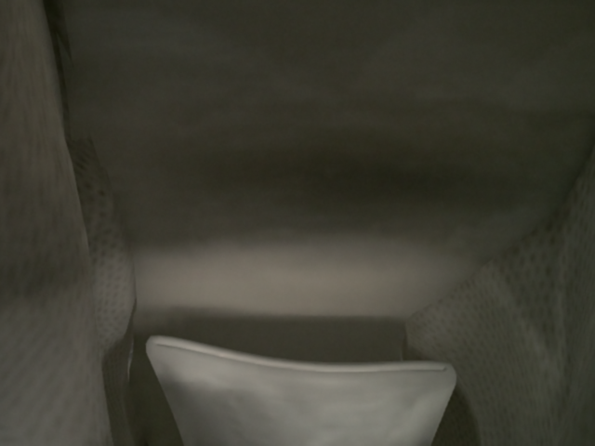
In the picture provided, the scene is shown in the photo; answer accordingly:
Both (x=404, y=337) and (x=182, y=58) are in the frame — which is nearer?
(x=182, y=58)

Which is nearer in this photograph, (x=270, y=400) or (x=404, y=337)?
(x=270, y=400)

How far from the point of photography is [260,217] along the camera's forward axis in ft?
0.29

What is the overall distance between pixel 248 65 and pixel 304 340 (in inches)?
3.17

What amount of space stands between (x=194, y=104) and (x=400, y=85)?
0.03m

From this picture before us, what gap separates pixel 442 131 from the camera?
0.07m

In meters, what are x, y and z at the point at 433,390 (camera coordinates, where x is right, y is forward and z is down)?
(0.019, 0.075, 0.024)

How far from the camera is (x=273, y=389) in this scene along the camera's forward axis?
0.07 meters

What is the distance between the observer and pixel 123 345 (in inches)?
4.94

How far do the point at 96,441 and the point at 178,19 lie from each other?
5.0cm

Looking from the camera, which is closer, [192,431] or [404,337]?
[192,431]

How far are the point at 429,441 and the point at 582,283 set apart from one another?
33mm

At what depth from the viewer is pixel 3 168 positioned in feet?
0.09

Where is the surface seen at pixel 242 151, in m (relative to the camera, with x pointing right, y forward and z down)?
(-0.008, 0.078, -0.010)

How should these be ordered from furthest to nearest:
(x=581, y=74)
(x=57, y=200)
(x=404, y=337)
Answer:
(x=404, y=337)
(x=581, y=74)
(x=57, y=200)

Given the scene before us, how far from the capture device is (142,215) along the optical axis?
93 mm

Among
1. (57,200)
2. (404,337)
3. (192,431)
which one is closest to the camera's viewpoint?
(57,200)

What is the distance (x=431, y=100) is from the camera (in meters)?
0.07

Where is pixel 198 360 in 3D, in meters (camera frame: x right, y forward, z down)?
(-0.014, 0.076, 0.020)

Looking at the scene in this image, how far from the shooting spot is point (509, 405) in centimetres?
9.1

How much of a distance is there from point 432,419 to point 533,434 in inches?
0.65

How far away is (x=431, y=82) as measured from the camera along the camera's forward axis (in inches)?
2.59
